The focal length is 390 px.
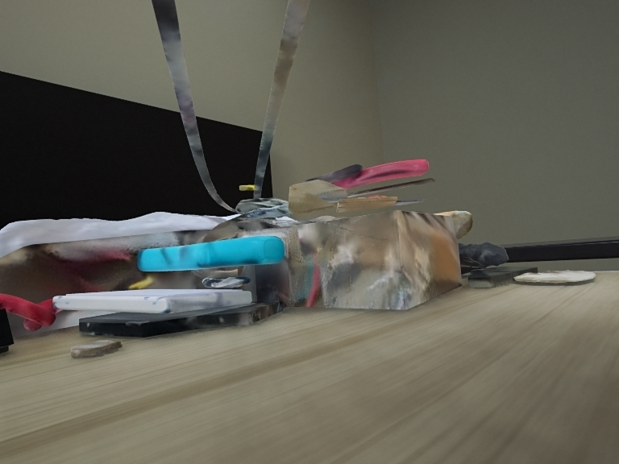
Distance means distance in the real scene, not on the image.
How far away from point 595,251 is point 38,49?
1529 mm

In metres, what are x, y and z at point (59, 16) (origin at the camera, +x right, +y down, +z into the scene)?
(-0.810, -0.698, 1.267)

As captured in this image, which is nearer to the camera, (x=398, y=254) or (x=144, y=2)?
(x=398, y=254)

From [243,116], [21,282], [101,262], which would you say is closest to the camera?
[21,282]

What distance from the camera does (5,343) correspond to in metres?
0.18

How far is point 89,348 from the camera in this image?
16.2 centimetres

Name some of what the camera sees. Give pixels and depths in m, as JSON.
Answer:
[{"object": "small beige chunk", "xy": [98, 348], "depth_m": 0.163}, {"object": "bright blue bar", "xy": [263, 248], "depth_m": 0.222}]

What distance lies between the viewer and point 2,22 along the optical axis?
115.4 centimetres

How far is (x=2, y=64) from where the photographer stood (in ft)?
3.75

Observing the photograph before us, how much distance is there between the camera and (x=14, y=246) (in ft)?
0.80

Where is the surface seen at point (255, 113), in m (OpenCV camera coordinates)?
(-0.255, -0.553, 1.832)

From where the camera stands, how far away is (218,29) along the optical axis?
1725mm

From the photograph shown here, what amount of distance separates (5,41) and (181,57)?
55.51 inches

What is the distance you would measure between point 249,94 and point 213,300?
175.3 cm

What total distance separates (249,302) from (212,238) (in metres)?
0.09

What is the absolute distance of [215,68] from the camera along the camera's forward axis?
1.69 metres

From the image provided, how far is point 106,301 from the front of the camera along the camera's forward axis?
8.26 inches

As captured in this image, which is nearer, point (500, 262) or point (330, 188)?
point (330, 188)
